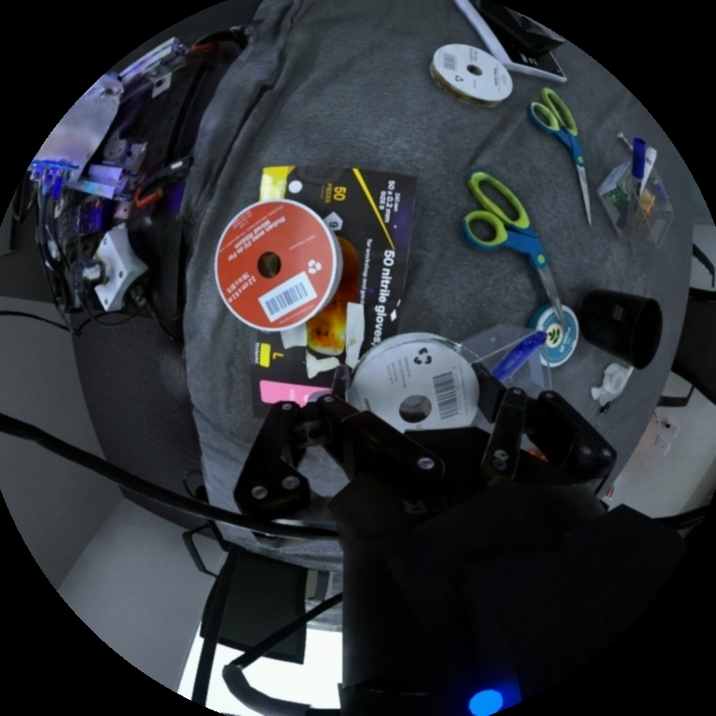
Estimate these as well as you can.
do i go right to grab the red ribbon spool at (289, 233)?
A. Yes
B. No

B

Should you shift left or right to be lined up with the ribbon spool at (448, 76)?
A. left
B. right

B

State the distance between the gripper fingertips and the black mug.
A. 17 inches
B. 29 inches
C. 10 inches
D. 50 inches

C

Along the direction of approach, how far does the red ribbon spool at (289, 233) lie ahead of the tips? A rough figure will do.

1 inch

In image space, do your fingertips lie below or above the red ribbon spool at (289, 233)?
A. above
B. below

B

